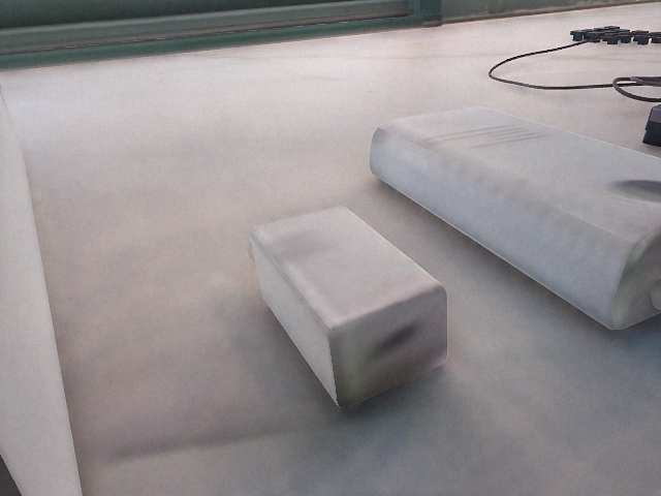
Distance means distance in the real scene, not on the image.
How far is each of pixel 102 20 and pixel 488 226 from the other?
0.680 metres

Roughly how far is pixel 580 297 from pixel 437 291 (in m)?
0.053

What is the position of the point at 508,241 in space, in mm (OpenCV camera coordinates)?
(60, -2, 175)

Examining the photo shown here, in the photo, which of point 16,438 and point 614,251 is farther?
point 614,251

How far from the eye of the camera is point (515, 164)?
0.621 feet

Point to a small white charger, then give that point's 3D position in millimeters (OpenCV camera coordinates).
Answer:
(342, 273), at (3, 7, 134)

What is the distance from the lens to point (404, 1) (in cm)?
86.0

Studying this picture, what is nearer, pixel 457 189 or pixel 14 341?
pixel 14 341

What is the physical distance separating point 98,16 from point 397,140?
24.04 inches

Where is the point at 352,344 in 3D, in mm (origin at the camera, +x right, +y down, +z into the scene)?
(5, 22, 120)

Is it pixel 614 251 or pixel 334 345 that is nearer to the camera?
pixel 334 345

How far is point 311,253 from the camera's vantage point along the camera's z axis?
0.468ft

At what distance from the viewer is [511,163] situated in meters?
0.190

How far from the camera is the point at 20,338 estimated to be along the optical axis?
0.316 feet

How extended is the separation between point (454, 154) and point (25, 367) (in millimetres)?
165

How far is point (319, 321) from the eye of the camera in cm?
11.9

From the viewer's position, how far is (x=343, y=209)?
0.167 metres

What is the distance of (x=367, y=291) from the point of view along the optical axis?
126 millimetres

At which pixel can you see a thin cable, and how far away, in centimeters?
[652, 80], 36.4 centimeters
